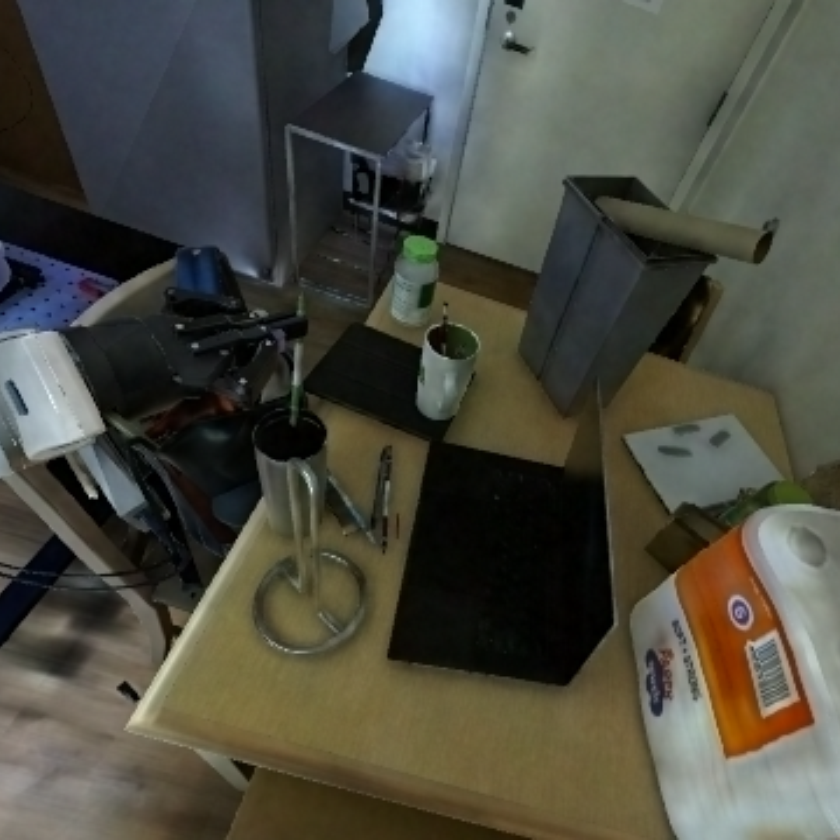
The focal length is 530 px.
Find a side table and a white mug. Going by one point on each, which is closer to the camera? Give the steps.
Side table: at (388, 110), depth ≈ 198.1 cm
White mug: at (444, 376), depth ≈ 78.5 cm
Comparison: 78.5 < 198.1
Closer: white mug
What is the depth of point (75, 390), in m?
0.30
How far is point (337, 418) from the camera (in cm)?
85.7
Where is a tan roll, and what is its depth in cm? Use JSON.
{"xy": [712, 229], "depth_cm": 72.8}
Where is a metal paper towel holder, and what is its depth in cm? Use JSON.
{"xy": [290, 467], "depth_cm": 44.3}
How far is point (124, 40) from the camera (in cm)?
151.7
